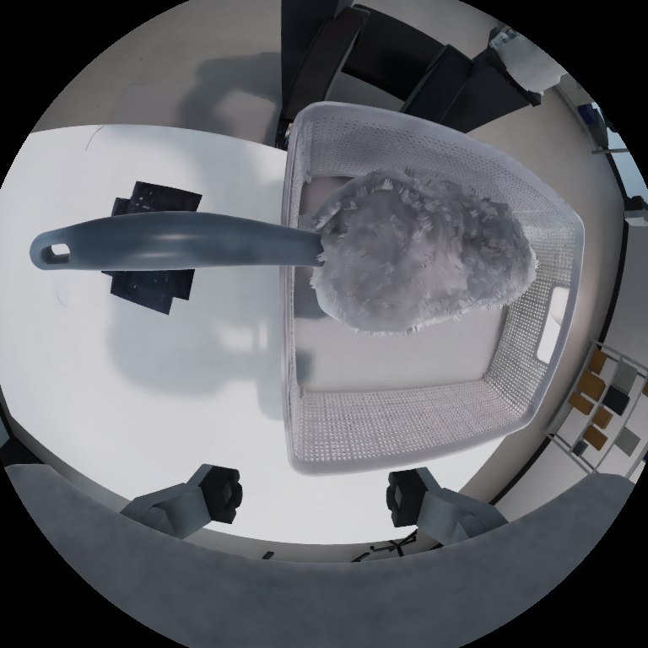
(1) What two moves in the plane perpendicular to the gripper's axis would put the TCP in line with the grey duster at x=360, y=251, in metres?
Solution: Right 0.020m, up 0.094m.
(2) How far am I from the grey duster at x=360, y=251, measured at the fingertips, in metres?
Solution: About 0.099m.
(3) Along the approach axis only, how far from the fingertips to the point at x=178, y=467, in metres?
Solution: About 0.240m.
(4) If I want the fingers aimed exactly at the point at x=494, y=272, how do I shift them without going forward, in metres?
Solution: Right 0.120m, up 0.097m.
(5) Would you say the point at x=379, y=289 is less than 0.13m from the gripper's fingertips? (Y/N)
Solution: Y.
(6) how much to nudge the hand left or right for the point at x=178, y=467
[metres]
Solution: Left 0.256m.
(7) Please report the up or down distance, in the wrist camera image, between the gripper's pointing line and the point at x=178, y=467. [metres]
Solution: Down 0.198m.
